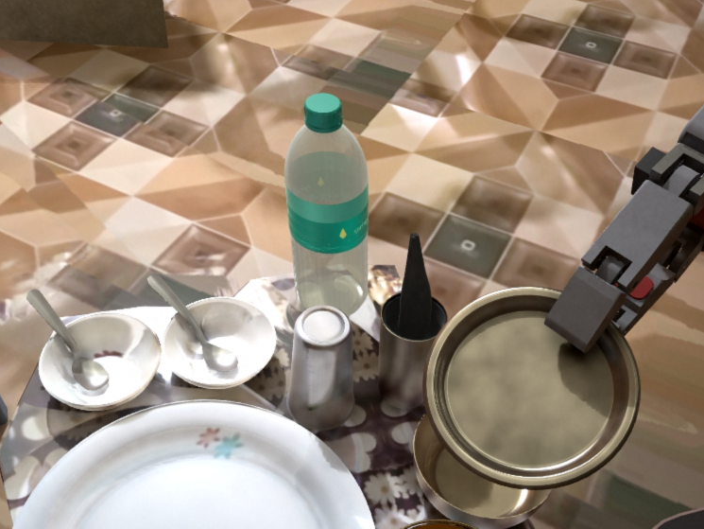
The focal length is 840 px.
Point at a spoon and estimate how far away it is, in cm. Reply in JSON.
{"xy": [89, 370], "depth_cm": 82.2}
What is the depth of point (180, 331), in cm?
84.3
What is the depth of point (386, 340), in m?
0.741
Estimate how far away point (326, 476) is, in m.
0.720
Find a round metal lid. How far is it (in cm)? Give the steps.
Position in the image: (549, 432)
Opposite edges: (438, 334), (622, 445)
Span in pixels = √((622 − 438)² + (445 − 334)²) = 215 px
Physical span ≈ 14.9 cm
Depth = focal length × physical span / span in pixels = 840 × 14.9 / 215 = 58.2 cm
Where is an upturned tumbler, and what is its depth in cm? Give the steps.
Position in the image: (329, 398)
Opposite edges: (291, 368), (352, 368)
Span in pixels = 352 − 291 = 61 px
Physical span ≈ 5.5 cm
Depth = focal length × physical span / span in pixels = 840 × 5.5 / 61 = 75.7 cm
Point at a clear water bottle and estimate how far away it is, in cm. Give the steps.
Position in the image: (326, 243)
Opposite edges: (288, 220), (368, 220)
Span in pixels = 368 − 288 = 80 px
Physical span ≈ 7.7 cm
Depth = focal length × physical span / span in pixels = 840 × 7.7 / 80 = 80.8 cm
